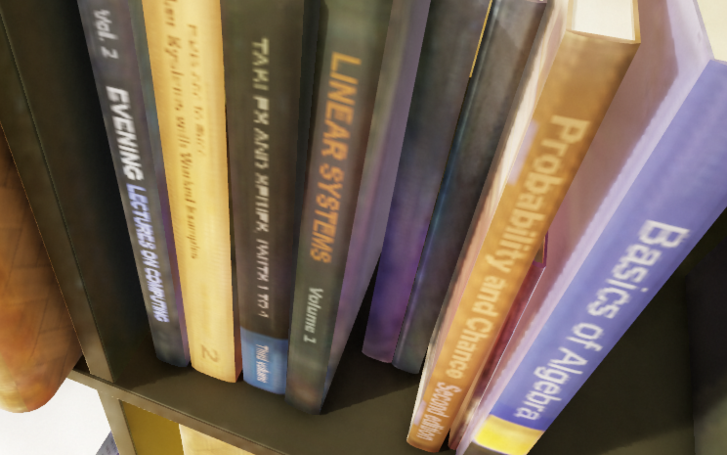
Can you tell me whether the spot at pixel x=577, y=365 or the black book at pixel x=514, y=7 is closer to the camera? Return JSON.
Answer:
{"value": "black book at pixel x=514, y=7"}
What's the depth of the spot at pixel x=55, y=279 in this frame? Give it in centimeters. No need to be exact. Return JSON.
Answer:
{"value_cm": 27}
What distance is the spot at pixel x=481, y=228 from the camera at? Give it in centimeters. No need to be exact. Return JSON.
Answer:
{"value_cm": 24}
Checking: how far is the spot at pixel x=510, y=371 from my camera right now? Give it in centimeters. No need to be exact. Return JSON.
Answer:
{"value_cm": 26}
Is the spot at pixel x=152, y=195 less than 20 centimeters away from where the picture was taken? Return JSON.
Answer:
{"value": false}
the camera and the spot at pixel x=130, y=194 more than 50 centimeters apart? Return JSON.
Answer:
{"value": false}
